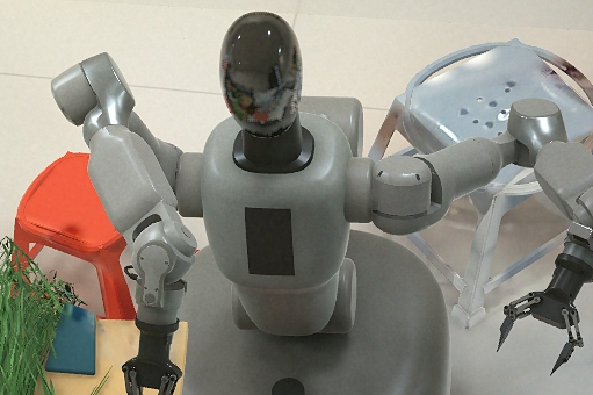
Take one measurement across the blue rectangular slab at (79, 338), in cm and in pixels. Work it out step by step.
Physical span ≈ 6.7 cm
Edges: (55, 337), (96, 340)
Span in the image = sqrt((96 - 55)^2 + (340 - 337)^2) = 41 px
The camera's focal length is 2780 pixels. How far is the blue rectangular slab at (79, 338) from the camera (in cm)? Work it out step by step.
Distance from the camera = focal length * physical span / span in the image = 2780 * 6.7 / 41 = 454.3 cm
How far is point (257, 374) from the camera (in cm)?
509.8
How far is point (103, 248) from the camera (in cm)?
530.7
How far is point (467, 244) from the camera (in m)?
5.597
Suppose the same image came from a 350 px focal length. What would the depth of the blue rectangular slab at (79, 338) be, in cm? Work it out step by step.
Distance from the camera = focal length * physical span / span in the image = 350 * 6.7 / 41 = 57.2 cm
